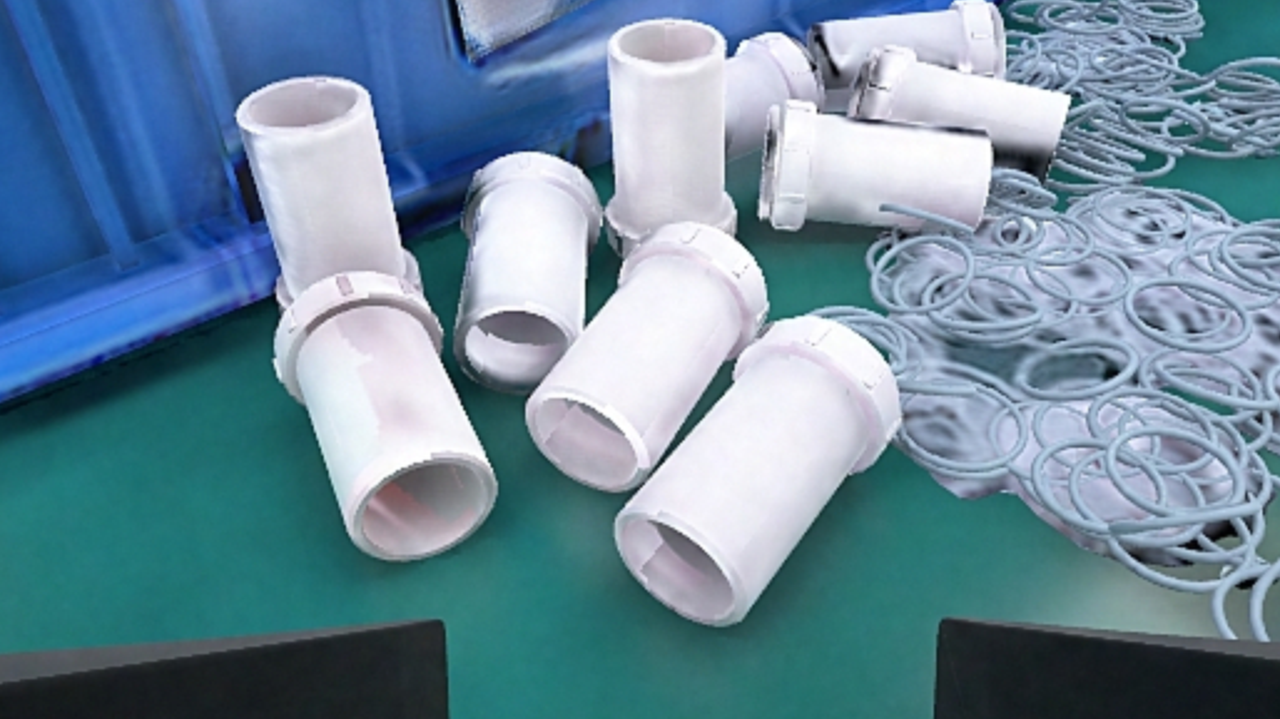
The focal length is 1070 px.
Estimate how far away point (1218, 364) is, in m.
0.213
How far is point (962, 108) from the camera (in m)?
0.259
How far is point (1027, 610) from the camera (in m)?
0.172
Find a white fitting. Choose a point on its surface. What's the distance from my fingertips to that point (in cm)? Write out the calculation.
Where the fingertips would meet: pixel (691, 685), depth ≈ 10.3 cm
White fitting: pixel (810, 419), depth ≈ 17.1 cm
Ahead = object depth - fingertip depth = 17.1 - 10.3 = 6.8 cm
Right of the fingertips ≈ 2.0 cm
Down from the fingertips ≈ -2.2 cm
Straight-line distance = √(ahead² + right² + down²) = √(6.8² + 2.0² + (-2.2)²) = 7.4 cm
